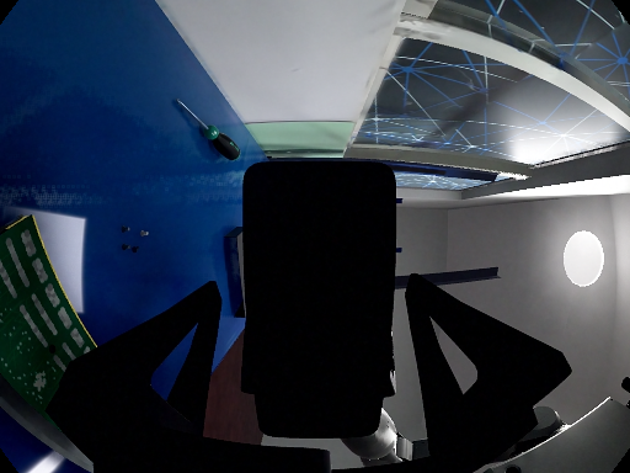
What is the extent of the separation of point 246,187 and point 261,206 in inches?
0.47

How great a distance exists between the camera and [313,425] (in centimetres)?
13.2

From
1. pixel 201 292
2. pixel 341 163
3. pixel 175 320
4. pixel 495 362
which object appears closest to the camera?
pixel 495 362

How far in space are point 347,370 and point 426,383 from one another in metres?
0.052

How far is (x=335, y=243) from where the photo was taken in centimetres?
12.6

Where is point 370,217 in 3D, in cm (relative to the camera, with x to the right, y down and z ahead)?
(2.7, -0.9, 12.5)

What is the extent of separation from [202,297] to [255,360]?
55mm

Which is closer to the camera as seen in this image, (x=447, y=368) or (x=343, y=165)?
(x=447, y=368)

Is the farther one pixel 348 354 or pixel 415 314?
pixel 348 354

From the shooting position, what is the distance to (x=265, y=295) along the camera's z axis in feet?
0.417

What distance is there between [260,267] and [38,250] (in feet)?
0.371

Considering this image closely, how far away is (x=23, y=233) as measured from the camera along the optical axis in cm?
6.1

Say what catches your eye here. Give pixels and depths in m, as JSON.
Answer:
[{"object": "phone", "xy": [332, 210], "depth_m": 0.125}, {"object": "green handled screwdriver", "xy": [224, 144], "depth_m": 0.316}]

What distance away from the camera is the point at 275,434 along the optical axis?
0.132m

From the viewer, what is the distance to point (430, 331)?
97 mm

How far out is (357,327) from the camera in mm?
128

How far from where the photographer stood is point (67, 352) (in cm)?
7.9

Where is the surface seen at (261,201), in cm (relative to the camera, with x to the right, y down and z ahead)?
(-2.6, -1.7, 12.5)
